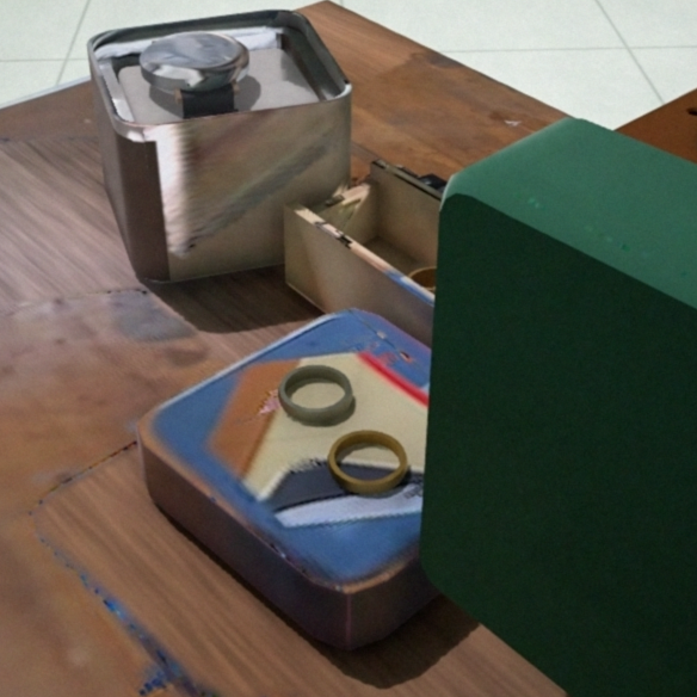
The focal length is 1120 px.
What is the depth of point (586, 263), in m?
0.168
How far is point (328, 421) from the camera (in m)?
0.318
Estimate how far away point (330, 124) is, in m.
0.394
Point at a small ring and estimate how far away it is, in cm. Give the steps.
Position in the image: (344, 382)
Edges: (278, 393), (352, 393)
Apparent size = 352 − 278 = 74 px
True size ≈ 2.2 cm
Depth = focal length × true size / apparent size = 1120 × 2.2 / 74 = 33.3 cm
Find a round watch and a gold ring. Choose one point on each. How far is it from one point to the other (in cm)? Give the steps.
Round watch: pixel (213, 87), depth ≈ 40.5 cm
Gold ring: pixel (381, 487), depth ≈ 29.3 cm
Difference in the image plane ≈ 13.3 cm
Depth difference = 40.5 − 29.3 = 11.2 cm
Total distance = √(difference in the image plane² + depth difference²) = √(13.3² + 11.2²) = 17.4 cm
